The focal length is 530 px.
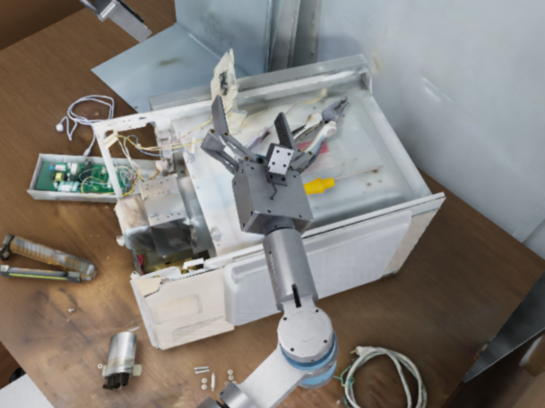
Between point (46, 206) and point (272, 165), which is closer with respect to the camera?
point (272, 165)

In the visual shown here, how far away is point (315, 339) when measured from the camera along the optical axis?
0.54m

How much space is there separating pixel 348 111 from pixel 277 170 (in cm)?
32.6

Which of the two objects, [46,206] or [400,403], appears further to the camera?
[46,206]

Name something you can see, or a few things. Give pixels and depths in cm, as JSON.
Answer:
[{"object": "yellow handled screwdriver", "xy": [328, 182], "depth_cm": 82.9}, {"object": "white power cord", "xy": [367, 352], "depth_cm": 96.8}, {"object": "silver capacitor", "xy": [117, 373], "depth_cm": 90.8}, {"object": "pliers", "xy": [314, 123], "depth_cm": 89.4}]

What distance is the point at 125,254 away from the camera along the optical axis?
1074 millimetres

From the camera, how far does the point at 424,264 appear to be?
1.11 meters

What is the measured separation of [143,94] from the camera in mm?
1307

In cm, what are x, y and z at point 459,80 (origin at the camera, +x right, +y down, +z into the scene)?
(36.6, -24.1, 104.0)

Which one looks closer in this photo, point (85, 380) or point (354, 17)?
point (85, 380)

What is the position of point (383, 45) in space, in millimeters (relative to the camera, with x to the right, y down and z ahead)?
(233, -335, 1125)

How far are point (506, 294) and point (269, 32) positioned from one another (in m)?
0.76

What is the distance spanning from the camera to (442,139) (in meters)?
1.16

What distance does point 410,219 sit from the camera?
2.724ft

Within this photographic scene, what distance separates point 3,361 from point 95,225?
0.88 meters

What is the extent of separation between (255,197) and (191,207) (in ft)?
0.85

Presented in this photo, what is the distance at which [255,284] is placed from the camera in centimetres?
80.0

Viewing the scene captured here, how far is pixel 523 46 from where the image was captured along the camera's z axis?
0.90 meters
